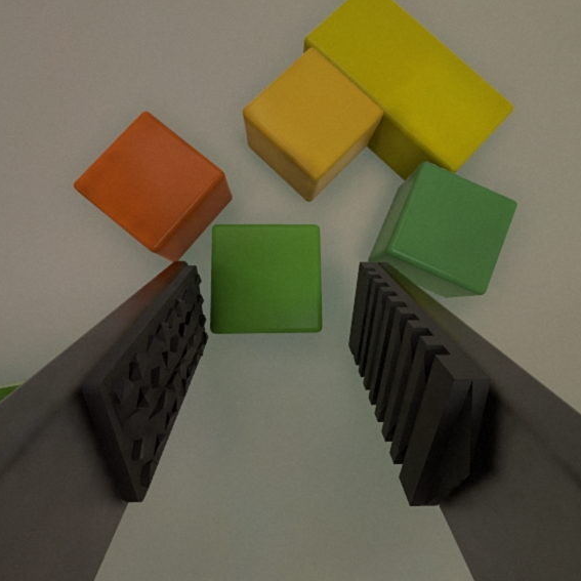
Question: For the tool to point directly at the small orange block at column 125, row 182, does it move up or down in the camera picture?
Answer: Should be up.

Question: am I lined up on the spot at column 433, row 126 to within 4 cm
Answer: no

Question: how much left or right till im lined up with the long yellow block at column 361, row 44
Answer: Estimate: 2 cm right.

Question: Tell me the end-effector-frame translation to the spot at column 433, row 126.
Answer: The fingertips will meet the spot at column 433, row 126 after a gripper-frame move of 4 cm right, 4 cm up and 3 cm forward.

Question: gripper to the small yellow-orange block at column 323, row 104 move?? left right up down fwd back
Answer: The fingertips need to go 1 cm right, 5 cm up and 3 cm forward.

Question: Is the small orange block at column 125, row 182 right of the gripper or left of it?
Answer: Left, that's it.

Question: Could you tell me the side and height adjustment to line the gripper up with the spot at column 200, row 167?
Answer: It needs 2 cm left and 3 cm up.

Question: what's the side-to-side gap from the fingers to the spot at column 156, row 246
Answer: It comes to 3 cm left.

